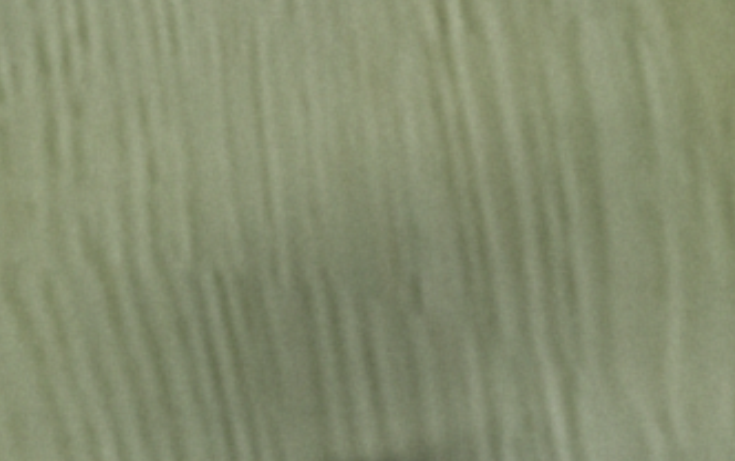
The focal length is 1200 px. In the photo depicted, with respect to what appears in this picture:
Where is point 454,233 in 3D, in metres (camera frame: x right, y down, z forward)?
(0.017, 0.001, 0.236)

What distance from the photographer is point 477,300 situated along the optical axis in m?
0.233

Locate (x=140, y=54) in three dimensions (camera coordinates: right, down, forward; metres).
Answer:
(-0.046, -0.036, 0.246)

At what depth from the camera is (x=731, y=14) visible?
24.7cm

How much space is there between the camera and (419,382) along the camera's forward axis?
9.04 inches

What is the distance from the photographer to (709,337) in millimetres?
231

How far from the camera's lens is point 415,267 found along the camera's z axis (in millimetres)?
235

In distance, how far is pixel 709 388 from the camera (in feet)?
0.751

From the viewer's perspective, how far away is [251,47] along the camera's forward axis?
24.6cm

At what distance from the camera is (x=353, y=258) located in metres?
0.235

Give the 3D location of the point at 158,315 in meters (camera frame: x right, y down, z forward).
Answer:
(-0.040, 0.016, 0.233)

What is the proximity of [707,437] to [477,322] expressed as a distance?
48 millimetres

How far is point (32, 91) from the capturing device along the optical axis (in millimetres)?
244
